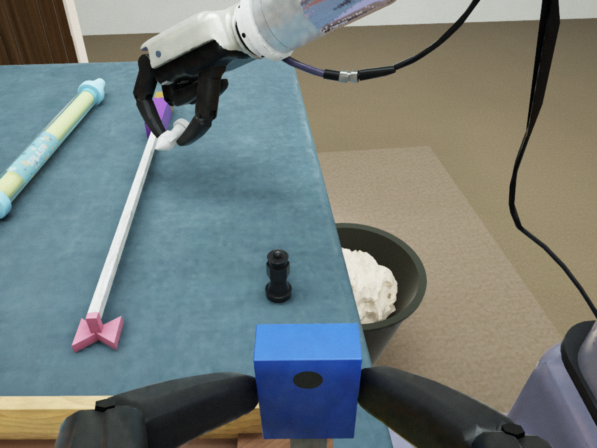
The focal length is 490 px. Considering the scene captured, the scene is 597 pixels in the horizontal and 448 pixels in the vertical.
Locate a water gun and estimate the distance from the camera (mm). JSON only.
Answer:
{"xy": [15, 185], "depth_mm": 489}

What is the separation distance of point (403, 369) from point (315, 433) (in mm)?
1111

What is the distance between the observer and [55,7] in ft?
3.812

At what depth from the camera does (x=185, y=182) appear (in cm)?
53.2

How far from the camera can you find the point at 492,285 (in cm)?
141.5

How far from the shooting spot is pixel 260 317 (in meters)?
0.384

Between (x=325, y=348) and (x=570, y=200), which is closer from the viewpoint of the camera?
(x=325, y=348)

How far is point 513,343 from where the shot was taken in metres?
1.252

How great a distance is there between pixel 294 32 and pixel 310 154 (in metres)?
0.206

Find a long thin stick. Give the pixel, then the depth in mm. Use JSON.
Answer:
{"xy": [90, 328], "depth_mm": 356}

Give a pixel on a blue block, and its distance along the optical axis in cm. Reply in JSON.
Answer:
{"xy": [309, 375], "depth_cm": 12.9}

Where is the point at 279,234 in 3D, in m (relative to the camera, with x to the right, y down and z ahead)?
(-0.018, 0.010, 0.464)

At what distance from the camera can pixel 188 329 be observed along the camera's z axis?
1.227 feet

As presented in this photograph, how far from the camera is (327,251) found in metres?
0.446

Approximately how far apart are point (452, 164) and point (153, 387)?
1.949 m

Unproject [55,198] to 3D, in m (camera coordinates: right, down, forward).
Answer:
(-0.253, -0.027, 0.507)

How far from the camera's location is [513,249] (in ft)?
5.051

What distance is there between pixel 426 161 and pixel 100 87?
150.7 cm

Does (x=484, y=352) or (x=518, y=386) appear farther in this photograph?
(x=484, y=352)

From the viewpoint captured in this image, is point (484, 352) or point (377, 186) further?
point (377, 186)

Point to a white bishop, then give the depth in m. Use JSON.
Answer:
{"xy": [169, 143], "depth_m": 0.473}

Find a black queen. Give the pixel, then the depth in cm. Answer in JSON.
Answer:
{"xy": [276, 265], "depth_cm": 37.2}
